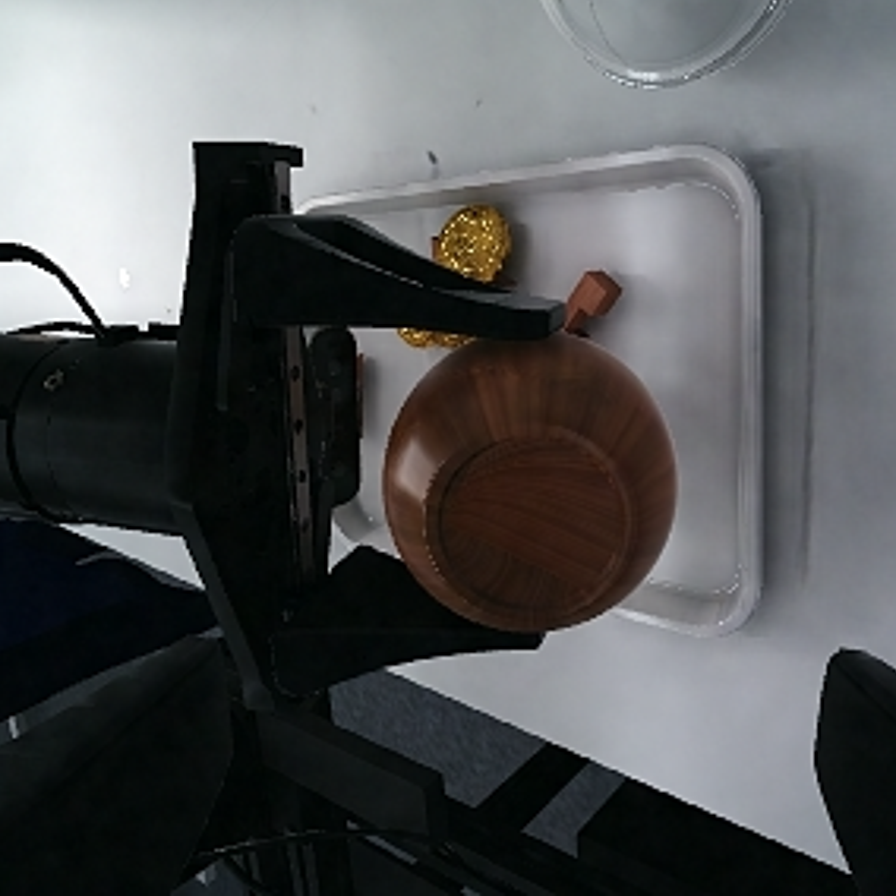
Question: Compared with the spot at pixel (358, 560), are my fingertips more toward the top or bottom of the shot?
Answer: Bottom.

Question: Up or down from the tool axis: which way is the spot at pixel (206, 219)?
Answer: Up.

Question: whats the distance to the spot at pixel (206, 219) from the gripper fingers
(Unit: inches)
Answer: Around 5.8 in.

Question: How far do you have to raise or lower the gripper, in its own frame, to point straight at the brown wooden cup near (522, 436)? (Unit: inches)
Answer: Up: 0.9 in.

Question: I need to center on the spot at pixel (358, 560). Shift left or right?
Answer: Left.

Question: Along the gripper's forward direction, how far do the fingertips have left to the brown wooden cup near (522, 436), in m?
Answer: Around 0.061 m.

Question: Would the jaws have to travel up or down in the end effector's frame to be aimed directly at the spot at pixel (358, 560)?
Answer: Down.

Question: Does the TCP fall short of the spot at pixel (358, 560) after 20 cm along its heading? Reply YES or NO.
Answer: NO.

